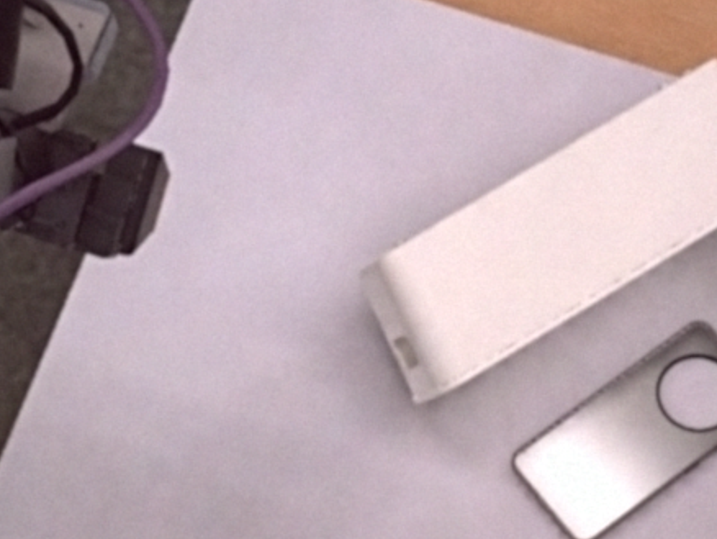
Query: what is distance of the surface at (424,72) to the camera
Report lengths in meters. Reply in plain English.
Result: Judging by eye, the surface at (424,72) is 2.19 metres from the camera.
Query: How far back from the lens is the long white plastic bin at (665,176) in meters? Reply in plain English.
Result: Along the camera's viewing axis, the long white plastic bin at (665,176) is 2.03 metres out.
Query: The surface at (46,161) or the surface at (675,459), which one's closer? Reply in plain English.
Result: Of the two, the surface at (675,459) and the surface at (46,161), the one nearest the camera is the surface at (46,161).
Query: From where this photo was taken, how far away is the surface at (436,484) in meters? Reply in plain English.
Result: From the lens, the surface at (436,484) is about 2.07 metres away.
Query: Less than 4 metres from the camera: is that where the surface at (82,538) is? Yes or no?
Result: yes
